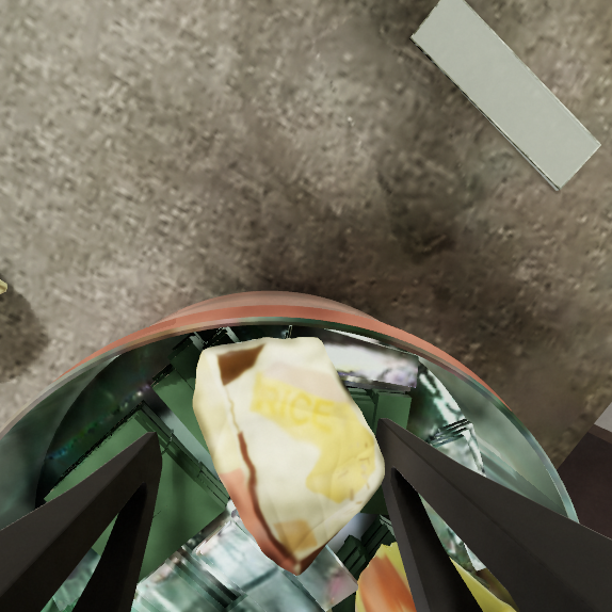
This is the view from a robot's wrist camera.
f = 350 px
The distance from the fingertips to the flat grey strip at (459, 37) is 18.5 centimeters.
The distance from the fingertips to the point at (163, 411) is 6.2 centimeters.
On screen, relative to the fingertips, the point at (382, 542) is lower.
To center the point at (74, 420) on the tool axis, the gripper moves 8.6 centimeters left and 2.3 centimeters down.
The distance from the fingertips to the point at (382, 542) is 7.9 centimeters.
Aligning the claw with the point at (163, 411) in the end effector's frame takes 4.5 centimeters left and 1.8 centimeters down.
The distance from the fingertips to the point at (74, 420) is 9.7 centimeters.
